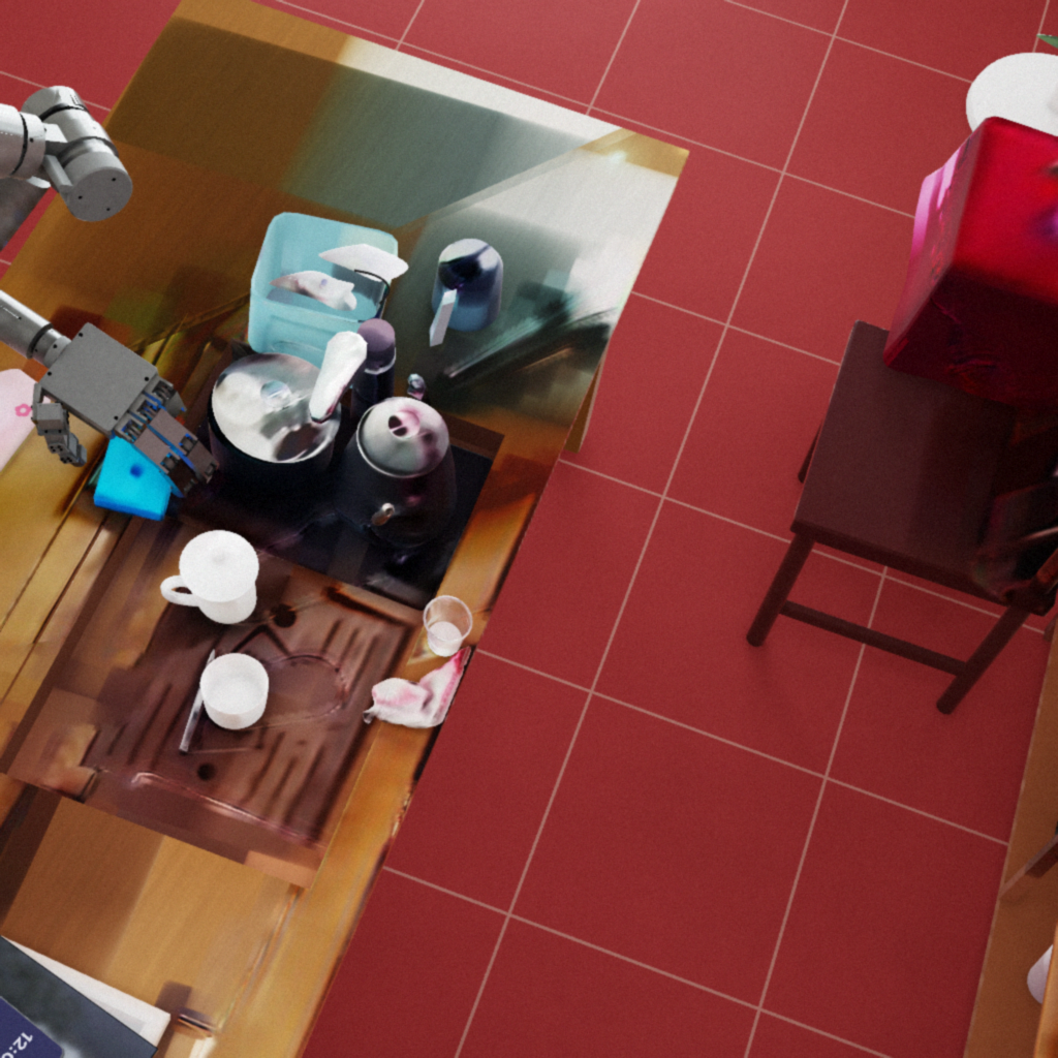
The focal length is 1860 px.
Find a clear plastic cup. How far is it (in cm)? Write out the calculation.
Location: (442, 631)
Edges: (447, 596), (447, 656)
Apparent span = 656 − 596 = 60 px
Physical span ≈ 7.3 cm
Depth = focal length × physical span / apparent span = 1860 × 7.3 / 60 = 226.3 cm
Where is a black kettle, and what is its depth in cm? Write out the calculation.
Location: (405, 525)
Edges: (333, 483), (456, 498)
Apparent span = √((456 − 333)² + (498 − 483)²) = 124 px
Physical span ≈ 15.3 cm
Depth = focal length × physical span / apparent span = 1860 × 15.3 / 124 = 229.5 cm
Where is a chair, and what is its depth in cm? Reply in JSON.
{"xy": [997, 527], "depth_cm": 275.5}
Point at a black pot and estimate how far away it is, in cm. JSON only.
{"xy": [271, 384], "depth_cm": 226.5}
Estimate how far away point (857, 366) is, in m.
2.87
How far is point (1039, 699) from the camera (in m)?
3.02
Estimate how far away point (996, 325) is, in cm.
272.0
